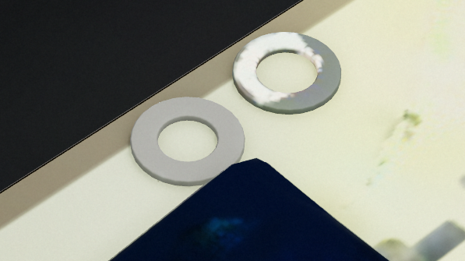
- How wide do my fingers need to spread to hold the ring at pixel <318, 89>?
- 2.2 inches
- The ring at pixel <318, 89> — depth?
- The ring at pixel <318, 89> sits about 39.9 inches away.
